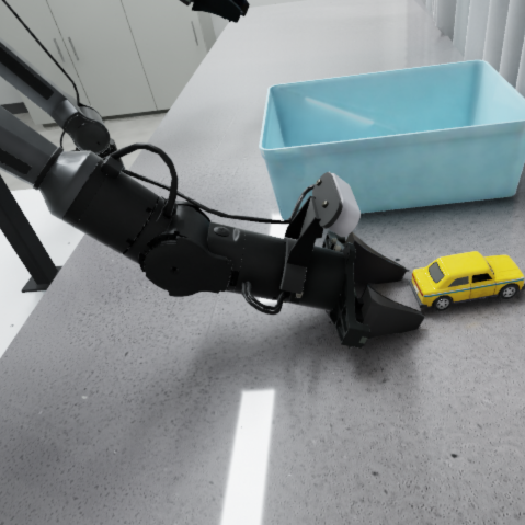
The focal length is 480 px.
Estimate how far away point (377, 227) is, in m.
0.585
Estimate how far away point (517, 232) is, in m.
0.547
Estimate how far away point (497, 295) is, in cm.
46.2
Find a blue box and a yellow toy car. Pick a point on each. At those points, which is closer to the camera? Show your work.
Blue box: pixel (353, 133), depth ≈ 75.2 cm
Yellow toy car: pixel (478, 280), depth ≈ 46.4 cm
Comparison: 46.4 < 75.2
Closer to the camera: yellow toy car
